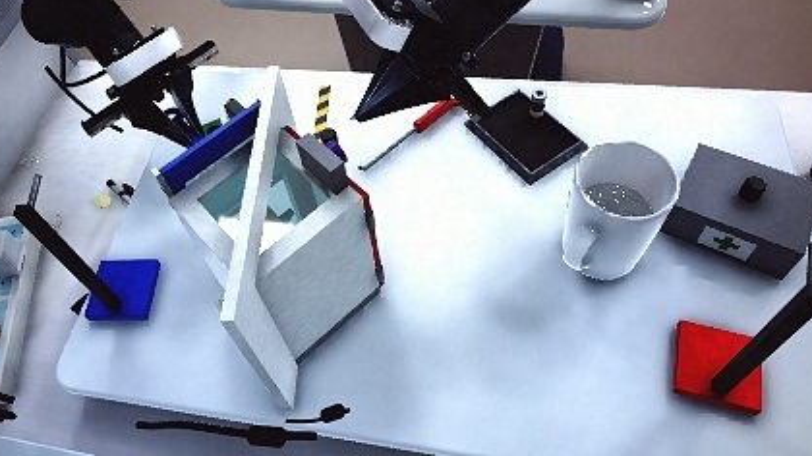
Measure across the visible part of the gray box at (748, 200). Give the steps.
Physical size ≈ 9.8 cm
Edge pixels: (725, 258), (763, 164)
Size in pixels = √((763 - 725)² + (258 - 164)²) = 101 px
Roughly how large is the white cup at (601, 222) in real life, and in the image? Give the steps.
Physical size ≈ 12.6 cm
Edge pixels: (574, 268), (647, 147)
Size in pixels = √((647 - 574)² + (268 - 147)²) = 141 px
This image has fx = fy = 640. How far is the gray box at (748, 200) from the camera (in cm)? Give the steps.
Depth = focal length · physical size / size in pixels = 640 · 9.8 / 101 = 62.1 cm
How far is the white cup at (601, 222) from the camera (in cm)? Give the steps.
Depth = focal length · physical size / size in pixels = 640 · 12.6 / 141 = 57.2 cm
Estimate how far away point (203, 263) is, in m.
0.702
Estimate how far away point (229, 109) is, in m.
0.554
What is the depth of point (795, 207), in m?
0.593
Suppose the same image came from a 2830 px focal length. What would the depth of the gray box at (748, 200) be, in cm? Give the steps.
Depth = focal length · physical size / size in pixels = 2830 · 9.8 / 101 = 274.6 cm
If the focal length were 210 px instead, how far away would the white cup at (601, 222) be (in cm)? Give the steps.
Depth = focal length · physical size / size in pixels = 210 · 12.6 / 141 = 18.8 cm
